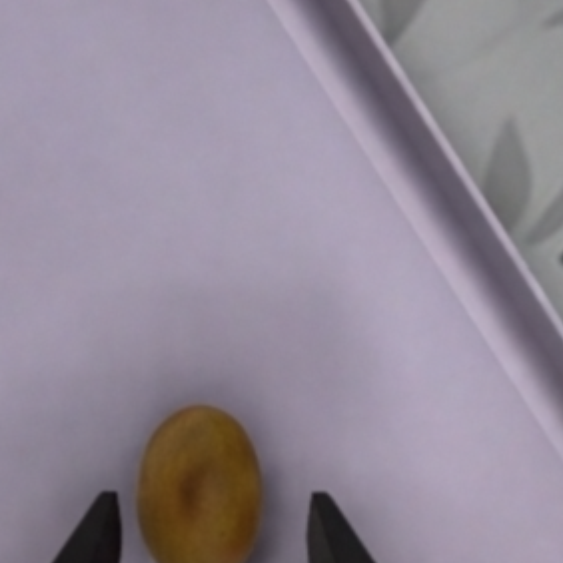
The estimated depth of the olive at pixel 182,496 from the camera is 114 mm.
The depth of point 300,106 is 141 mm.
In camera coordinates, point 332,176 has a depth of 142 mm.
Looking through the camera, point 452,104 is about 149 mm away.
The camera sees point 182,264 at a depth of 139 mm.
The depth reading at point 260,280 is 141 mm.
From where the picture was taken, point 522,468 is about 149 mm away.
